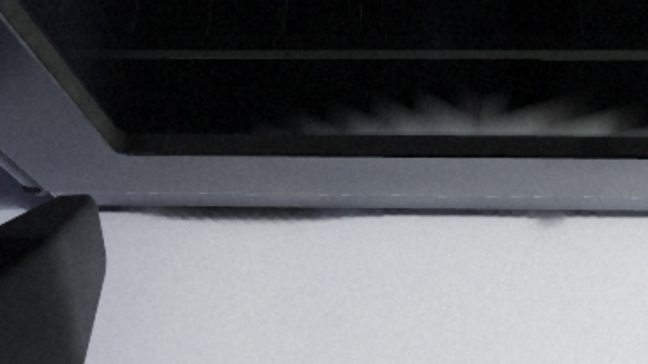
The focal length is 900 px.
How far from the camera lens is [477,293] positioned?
0.42 m

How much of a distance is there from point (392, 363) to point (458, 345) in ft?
0.10

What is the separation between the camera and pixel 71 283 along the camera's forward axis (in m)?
0.10

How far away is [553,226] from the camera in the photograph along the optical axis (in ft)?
1.42

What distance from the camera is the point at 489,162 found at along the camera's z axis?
0.36 metres

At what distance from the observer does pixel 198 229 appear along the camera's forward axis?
0.45 metres

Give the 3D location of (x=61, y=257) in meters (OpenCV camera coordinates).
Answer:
(-0.028, 0.008, 0.099)

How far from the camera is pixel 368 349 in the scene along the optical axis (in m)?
0.42

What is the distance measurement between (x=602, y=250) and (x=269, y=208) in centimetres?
16.3

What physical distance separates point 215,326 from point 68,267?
13.30 inches

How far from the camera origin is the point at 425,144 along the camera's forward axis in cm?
36.2

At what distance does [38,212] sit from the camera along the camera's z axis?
0.339 ft

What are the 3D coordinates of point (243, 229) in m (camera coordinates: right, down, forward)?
(-0.039, 0.023, 0.449)

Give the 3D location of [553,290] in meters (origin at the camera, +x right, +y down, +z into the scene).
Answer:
(0.108, 0.051, 0.420)

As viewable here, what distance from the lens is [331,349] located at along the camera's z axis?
0.42m
